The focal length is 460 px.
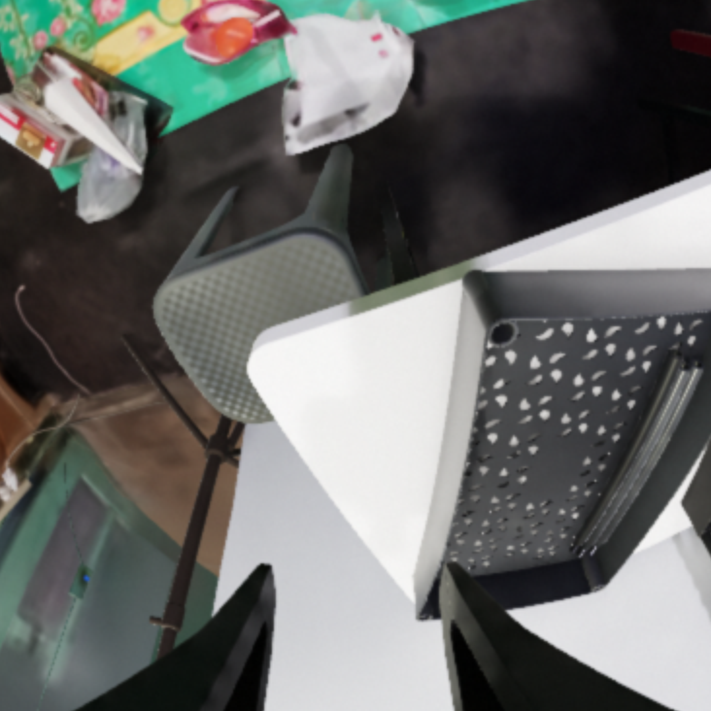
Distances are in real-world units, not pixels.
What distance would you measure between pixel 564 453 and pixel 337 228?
0.358 metres

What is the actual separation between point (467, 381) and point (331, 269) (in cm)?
31.2

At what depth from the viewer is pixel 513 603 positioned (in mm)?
388

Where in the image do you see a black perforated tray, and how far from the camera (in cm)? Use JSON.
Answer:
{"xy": [502, 313], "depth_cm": 18.7}

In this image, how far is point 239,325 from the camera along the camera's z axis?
0.553 m

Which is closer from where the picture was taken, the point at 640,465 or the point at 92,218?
the point at 640,465

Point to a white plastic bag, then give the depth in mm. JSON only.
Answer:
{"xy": [323, 109], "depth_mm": 635}

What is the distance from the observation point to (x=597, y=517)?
34.8 centimetres

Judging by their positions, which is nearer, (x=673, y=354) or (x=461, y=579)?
(x=461, y=579)

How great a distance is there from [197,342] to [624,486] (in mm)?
505

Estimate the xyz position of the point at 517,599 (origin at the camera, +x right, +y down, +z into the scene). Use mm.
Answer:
(155, 246, 391)

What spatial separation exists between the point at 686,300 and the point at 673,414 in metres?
0.127

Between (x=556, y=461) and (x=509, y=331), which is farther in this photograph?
(x=556, y=461)

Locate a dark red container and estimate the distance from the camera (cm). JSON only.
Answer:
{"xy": [214, 41], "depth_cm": 64.3}

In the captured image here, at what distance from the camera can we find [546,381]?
10.43 inches

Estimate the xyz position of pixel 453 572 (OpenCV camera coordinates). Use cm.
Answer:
(2.3, 5.3, 10.0)

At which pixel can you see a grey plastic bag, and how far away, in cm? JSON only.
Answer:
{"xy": [115, 185], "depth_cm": 69.8}

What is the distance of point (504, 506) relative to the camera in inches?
13.47

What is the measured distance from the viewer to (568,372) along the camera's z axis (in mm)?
261

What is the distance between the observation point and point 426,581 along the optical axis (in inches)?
13.67

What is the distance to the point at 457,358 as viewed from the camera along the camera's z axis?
0.812 ft
